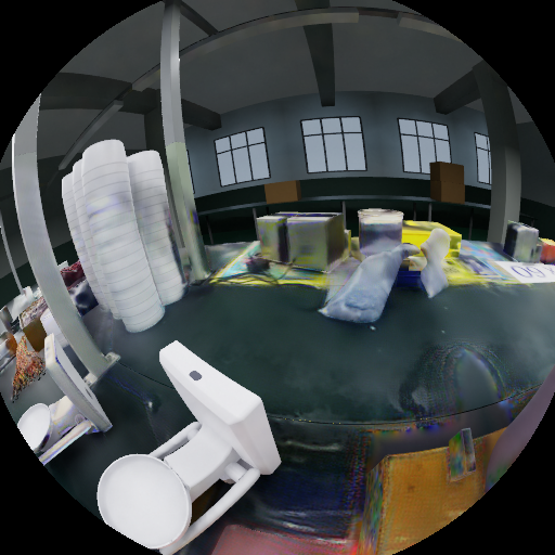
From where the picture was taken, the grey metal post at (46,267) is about 17.4 centimetres away.
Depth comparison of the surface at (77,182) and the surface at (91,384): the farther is the surface at (77,182).
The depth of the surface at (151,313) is 41.4 centimetres.
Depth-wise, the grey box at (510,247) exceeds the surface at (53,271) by 27.0 centimetres.
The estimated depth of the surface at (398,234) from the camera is 44.1 centimetres.
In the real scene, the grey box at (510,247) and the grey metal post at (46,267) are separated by 136.5 centimetres, point to point.
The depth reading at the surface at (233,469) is 12.3 centimetres.
